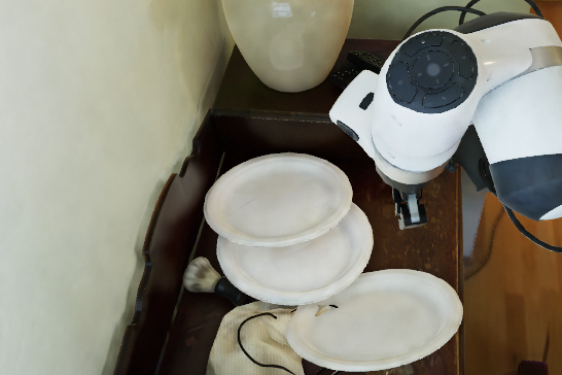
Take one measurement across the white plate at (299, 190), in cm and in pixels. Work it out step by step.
Actual size ~ 25.8 cm
Edge pixels: (203, 212), (351, 187)
Apparent size = sqrt((351 - 203)**2 + (212 - 187)**2) = 150 px
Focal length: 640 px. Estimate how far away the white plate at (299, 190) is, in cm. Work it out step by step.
Depth = focal length * actual size / apparent size = 640 * 25.8 / 150 = 110.1 cm
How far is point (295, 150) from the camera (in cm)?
123.1
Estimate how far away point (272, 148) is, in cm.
123.5
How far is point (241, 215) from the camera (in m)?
1.102
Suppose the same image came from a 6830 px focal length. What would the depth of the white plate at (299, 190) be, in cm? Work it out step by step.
Depth = focal length * actual size / apparent size = 6830 * 25.8 / 150 = 1174.8 cm
